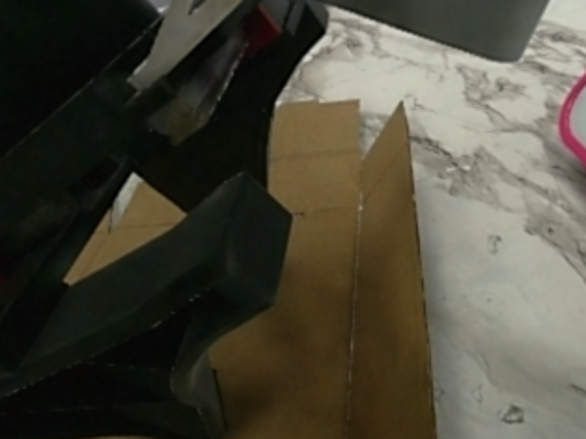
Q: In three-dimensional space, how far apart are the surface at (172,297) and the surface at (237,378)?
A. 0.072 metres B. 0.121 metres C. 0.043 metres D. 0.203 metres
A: B.
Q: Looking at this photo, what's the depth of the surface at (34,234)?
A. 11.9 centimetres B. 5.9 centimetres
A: A.
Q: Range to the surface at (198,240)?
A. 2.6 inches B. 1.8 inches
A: A.
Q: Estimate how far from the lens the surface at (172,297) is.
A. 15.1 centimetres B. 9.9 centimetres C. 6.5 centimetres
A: C.
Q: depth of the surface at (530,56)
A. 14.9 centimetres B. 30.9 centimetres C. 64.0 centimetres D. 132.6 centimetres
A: B.
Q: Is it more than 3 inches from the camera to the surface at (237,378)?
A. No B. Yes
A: B.
